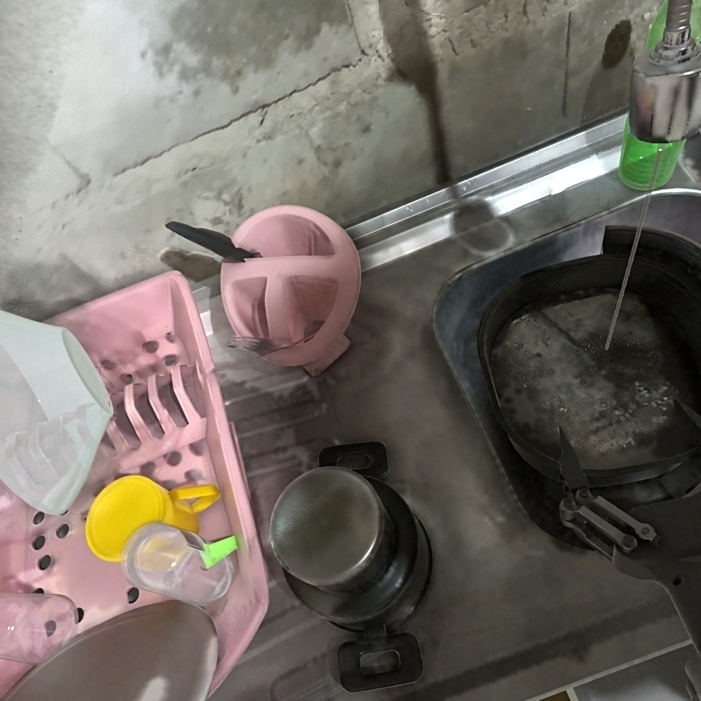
(1) How wide do my fingers need to spread to hold the clear cup seen at (165, 566) (inches)? Number only.
Solution: 2.3
(2) What depth does the camera see the black utensil at (inches)? Number only.
Solution: 23.1
(3) From this vantage point, how far off is the steel fork (inches)? Number only.
Solution: 22.2
